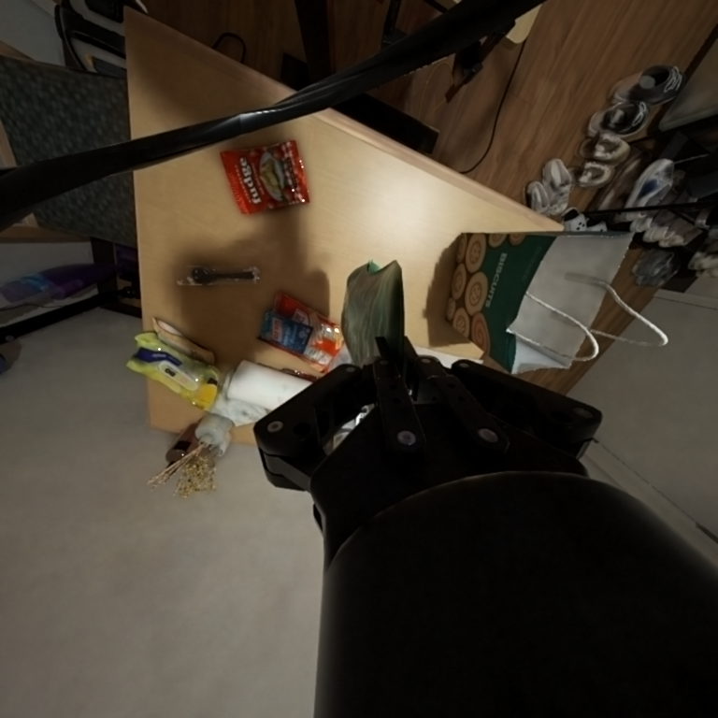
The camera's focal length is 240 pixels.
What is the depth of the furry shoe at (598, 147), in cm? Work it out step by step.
True size ≈ 23.6 cm
Opposite edges: (580, 141), (627, 157)
Size in pixels = √((627 - 580)² + (157 - 141)²) = 50 px
Depth = focal length × true size / size in pixels = 240 × 23.6 / 50 = 113.3 cm
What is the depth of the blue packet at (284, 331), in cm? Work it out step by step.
True size ≈ 11.9 cm
Opposite edges: (263, 324), (308, 341)
Size in pixels = √((308 - 263)² + (341 - 324)²) = 48 px
Depth = focal length × true size / size in pixels = 240 × 11.9 / 48 = 59.5 cm
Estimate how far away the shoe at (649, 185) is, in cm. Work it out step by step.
True size ≈ 12.4 cm
Opposite edges: (638, 177), (663, 196)
Size in pixels = √((663 - 638)² + (196 - 177)²) = 31 px
Depth = focal length × true size / size in pixels = 240 × 12.4 / 31 = 96.0 cm
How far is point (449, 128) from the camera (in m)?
1.048
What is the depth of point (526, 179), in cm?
115.7
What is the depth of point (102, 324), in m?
1.095
